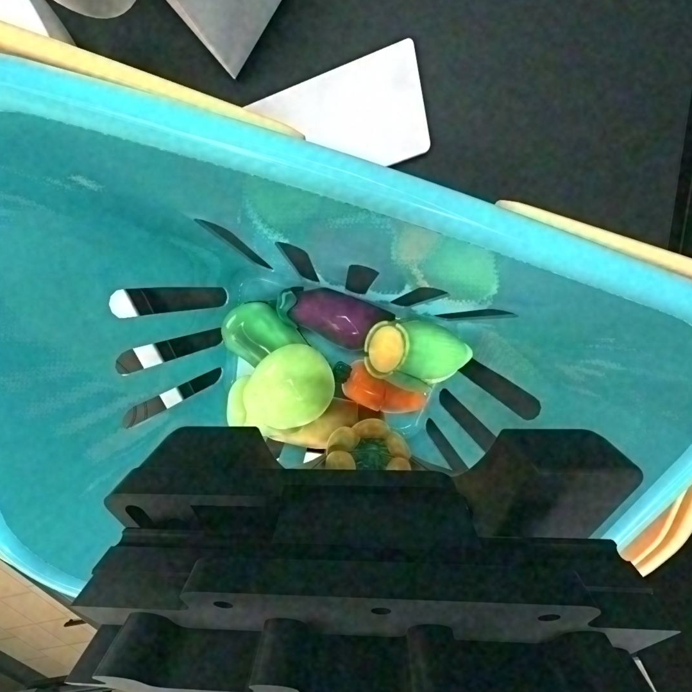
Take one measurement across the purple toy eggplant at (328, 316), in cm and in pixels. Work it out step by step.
True size ≈ 3.0 cm
Opposite edges: (321, 336), (339, 291)
Apparent size = sqrt((339 - 321)^2 + (336 - 291)^2) = 48 px
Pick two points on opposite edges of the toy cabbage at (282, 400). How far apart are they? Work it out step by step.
True size ≈ 4.2 cm
Opposite edges: (257, 365), (302, 427)
Apparent size = sqrt((302 - 257)^2 + (427 - 365)^2) = 77 px
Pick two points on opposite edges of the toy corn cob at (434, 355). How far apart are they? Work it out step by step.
True size ≈ 3.3 cm
Opposite edges: (434, 323), (434, 378)
Apparent size = 378 - 323 = 55 px
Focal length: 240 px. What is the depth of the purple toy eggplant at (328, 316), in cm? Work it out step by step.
Depth = focal length * true size / apparent size = 240 * 3.0 / 48 = 15.0 cm
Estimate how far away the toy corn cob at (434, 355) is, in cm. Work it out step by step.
Depth = focal length * true size / apparent size = 240 * 3.3 / 55 = 14.4 cm
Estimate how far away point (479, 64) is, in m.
0.133
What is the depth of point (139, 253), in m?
0.103
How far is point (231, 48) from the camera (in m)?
0.118
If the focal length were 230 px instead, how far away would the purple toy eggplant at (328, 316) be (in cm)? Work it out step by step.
Depth = focal length * true size / apparent size = 230 * 3.0 / 48 = 14.4 cm
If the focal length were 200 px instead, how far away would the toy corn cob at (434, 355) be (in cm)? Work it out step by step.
Depth = focal length * true size / apparent size = 200 * 3.3 / 55 = 12.0 cm
